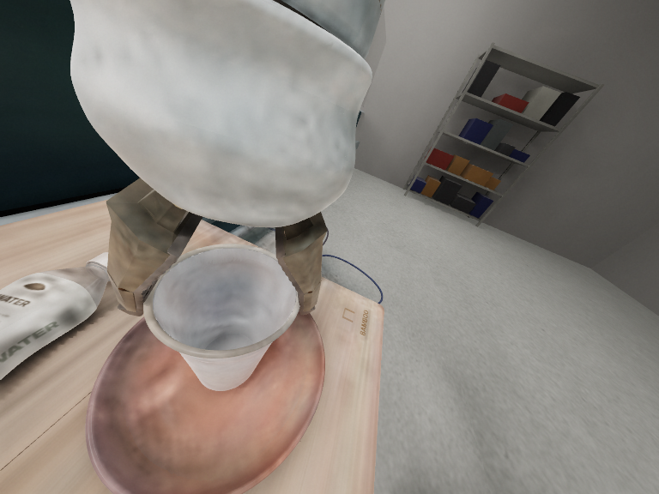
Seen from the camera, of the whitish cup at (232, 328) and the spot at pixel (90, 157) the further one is the spot at pixel (90, 157).
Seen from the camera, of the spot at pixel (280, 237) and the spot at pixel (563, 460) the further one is the spot at pixel (563, 460).
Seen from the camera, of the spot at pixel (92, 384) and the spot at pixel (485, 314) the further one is the spot at pixel (485, 314).
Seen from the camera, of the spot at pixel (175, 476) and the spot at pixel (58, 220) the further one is the spot at pixel (58, 220).
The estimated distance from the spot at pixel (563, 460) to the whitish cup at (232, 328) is 128.7 cm.
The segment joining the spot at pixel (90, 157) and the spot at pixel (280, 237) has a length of 58.5 cm.
